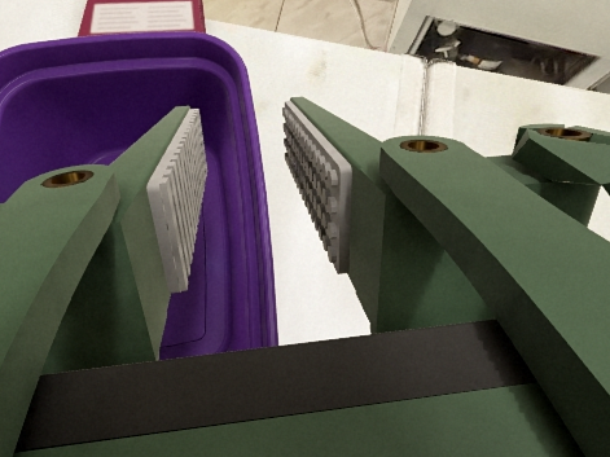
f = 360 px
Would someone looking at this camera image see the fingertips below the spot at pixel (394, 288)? No.
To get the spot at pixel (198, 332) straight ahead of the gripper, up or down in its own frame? Down.
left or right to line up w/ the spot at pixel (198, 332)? Left.
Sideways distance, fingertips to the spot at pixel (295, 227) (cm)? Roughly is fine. 4 cm right.
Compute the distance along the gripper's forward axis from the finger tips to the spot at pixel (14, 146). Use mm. 55 mm.
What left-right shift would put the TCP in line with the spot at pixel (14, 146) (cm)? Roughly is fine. 11 cm left.
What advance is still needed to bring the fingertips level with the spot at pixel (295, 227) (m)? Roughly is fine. 0.12 m.
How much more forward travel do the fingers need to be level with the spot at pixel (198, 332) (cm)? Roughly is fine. 2 cm.
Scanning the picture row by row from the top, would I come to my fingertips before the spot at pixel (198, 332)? Yes.
